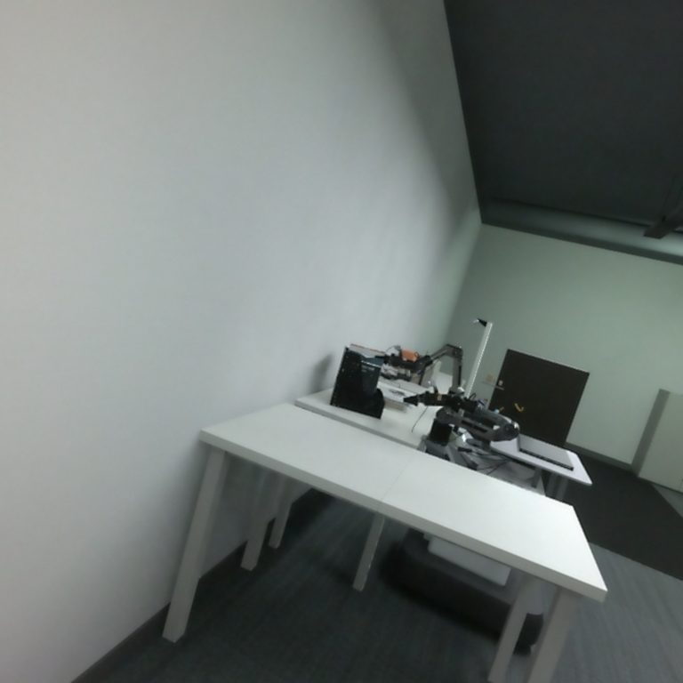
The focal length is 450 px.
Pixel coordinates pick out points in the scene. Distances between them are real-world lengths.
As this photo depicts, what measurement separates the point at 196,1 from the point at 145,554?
4.733 feet

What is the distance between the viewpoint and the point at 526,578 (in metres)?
1.69

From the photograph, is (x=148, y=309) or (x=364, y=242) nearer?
(x=148, y=309)

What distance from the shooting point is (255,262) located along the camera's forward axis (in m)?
1.43

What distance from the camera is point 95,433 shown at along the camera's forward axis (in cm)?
102.9

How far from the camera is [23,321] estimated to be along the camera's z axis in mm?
796

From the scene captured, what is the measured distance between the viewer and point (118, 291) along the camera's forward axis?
38.09 inches

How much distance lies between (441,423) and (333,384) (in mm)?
757

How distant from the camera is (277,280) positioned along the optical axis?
5.211ft

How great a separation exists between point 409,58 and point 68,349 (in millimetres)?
2007

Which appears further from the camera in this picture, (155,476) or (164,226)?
(155,476)

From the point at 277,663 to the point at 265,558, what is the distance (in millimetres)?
564

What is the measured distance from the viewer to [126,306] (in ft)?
3.28

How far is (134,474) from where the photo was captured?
1198 mm

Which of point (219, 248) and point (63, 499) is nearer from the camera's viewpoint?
point (63, 499)

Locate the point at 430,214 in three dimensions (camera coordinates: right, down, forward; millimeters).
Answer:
(700, -992, 3511)

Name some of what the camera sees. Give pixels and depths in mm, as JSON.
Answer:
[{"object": "laptop", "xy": [551, 455], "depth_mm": 2045}, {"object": "black book stand", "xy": [371, 413], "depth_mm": 2149}]

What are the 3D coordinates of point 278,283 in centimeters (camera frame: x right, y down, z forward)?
(-22.5, -20.9, 160.6)
